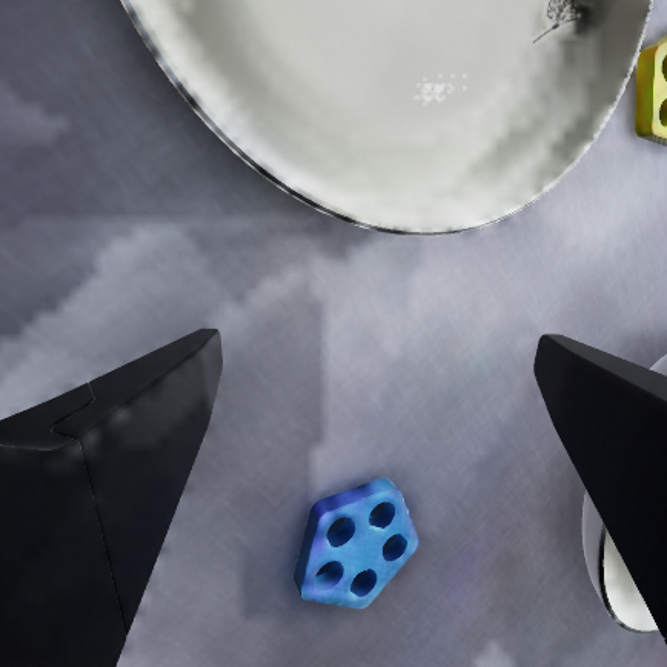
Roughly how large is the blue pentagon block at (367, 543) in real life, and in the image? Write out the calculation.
Real span ≈ 5.1 cm
Endpoints: (295, 570), (414, 527)
Apparent span = √((414 − 295)² + (570 − 527)²) = 127 px
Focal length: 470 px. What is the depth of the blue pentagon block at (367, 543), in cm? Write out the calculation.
Distance = focal length × real span ÷ apparent span = 470 × 5.1 ÷ 127 = 18.9 cm
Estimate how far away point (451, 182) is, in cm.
15.7
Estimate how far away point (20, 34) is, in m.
0.113
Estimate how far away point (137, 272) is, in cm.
13.5
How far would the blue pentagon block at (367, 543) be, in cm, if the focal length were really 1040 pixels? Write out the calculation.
Distance = focal length × real span ÷ apparent span = 1040 × 5.1 ÷ 127 = 41.8 cm
